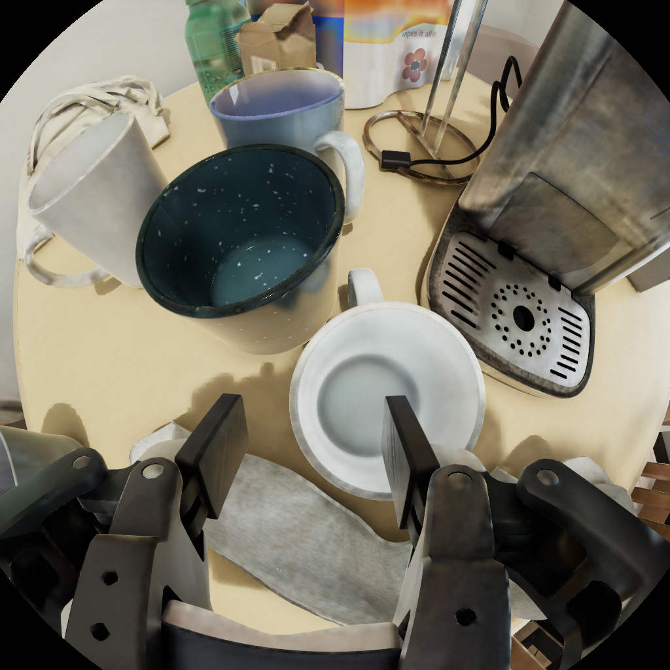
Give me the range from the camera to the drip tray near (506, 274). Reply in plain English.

The distance between the lens and the drip tray near (506, 274) is 7.3 inches.

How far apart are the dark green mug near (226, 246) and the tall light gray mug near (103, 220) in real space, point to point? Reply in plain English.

The direct distance between the dark green mug near (226, 246) and the tall light gray mug near (103, 220) works out to 3.7 inches.

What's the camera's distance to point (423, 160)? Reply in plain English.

The distance between the lens and point (423, 160) is 8.8 inches.

